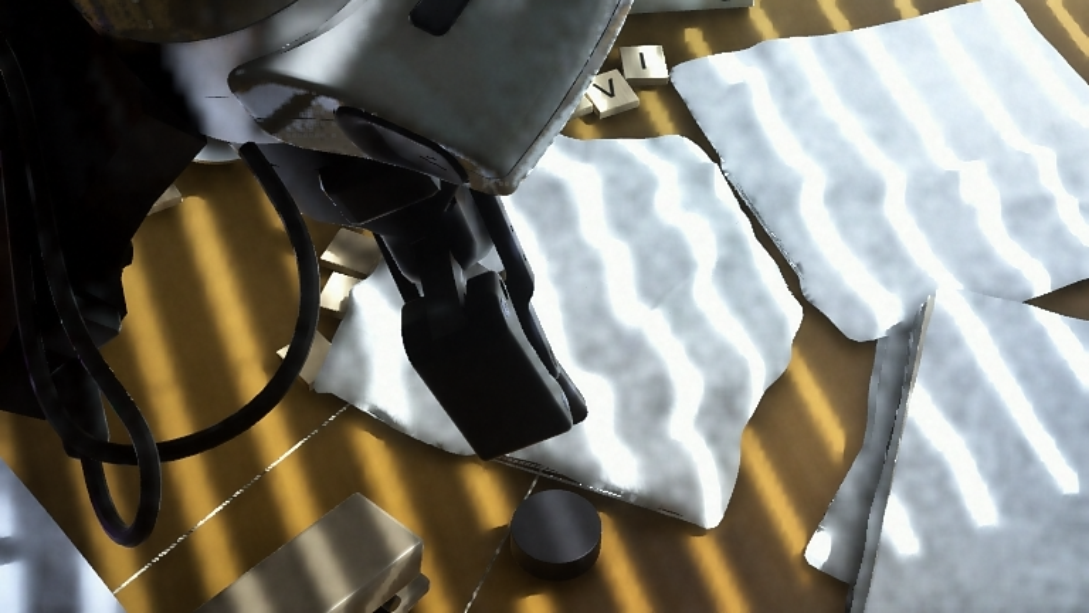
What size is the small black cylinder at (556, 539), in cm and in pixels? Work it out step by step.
Physical size: about 3.2 cm
Edge pixels: (556, 489), (556, 581)
Size in the image = 581 - 489 = 92 px
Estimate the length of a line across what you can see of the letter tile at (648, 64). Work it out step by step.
Physical size: about 1.9 cm
Edge pixels: (621, 66), (666, 64)
Size in the image = sqrt((666 - 621)^2 + (66 - 64)^2) = 45 px
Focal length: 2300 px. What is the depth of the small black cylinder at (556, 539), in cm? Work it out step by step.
Depth = focal length * physical size / size in the image = 2300 * 3.2 / 92 = 80.0 cm
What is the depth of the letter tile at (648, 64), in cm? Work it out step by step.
Depth = focal length * physical size / size in the image = 2300 * 1.9 / 45 = 97.1 cm
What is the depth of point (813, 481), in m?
0.808
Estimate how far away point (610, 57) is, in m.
0.954
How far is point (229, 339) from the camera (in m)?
0.845
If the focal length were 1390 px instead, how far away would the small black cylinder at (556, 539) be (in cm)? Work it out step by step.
Depth = focal length * physical size / size in the image = 1390 * 3.2 / 92 = 48.3 cm
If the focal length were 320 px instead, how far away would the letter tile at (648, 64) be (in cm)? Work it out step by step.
Depth = focal length * physical size / size in the image = 320 * 1.9 / 45 = 13.5 cm
